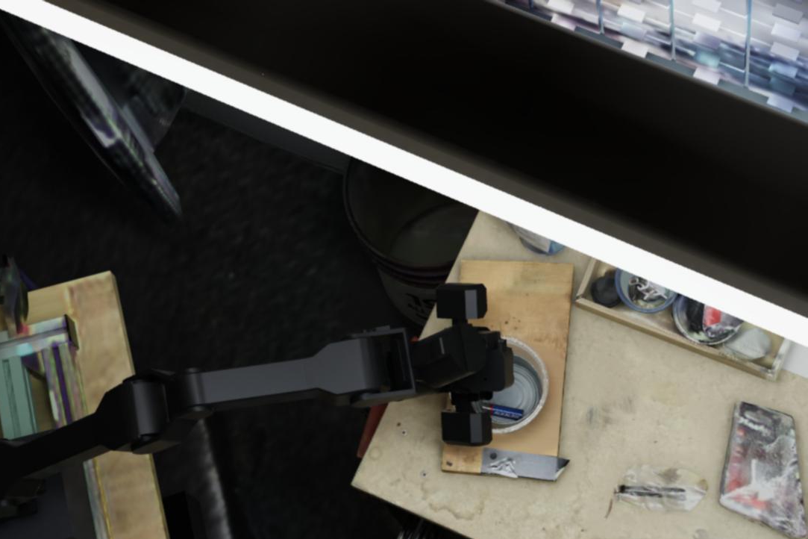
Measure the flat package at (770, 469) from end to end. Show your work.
Real size ≈ 13.5 cm
Opposite edges: (761, 523), (780, 411)
Size in the image = √((780 − 761)² + (523 − 411)²) = 114 px
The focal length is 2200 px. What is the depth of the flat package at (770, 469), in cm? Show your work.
Distance from the camera = focal length × real size ÷ size in the image = 2200 × 13.5 ÷ 114 = 260.5 cm
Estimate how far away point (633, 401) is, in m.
2.635
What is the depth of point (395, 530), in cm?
292.9
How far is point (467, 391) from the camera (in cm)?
250.3
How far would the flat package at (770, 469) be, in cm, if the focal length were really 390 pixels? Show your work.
Distance from the camera = focal length × real size ÷ size in the image = 390 × 13.5 ÷ 114 = 46.2 cm
